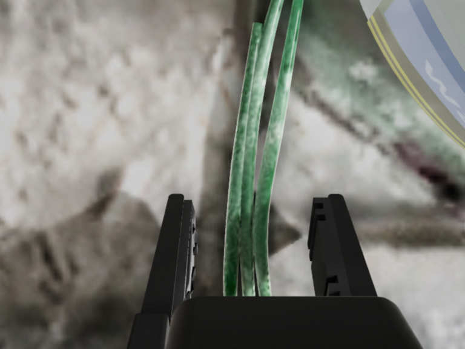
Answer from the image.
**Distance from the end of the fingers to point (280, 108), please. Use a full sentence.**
The gap between the jaw tips and point (280, 108) is about 28 mm.

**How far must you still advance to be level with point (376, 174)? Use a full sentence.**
The forward offset of point (376, 174) from the gripper's fingertips along the tool axis is 14 mm.

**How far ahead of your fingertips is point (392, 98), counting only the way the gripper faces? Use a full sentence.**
The along-axis distance from the fingertips to point (392, 98) works out to 23 mm.

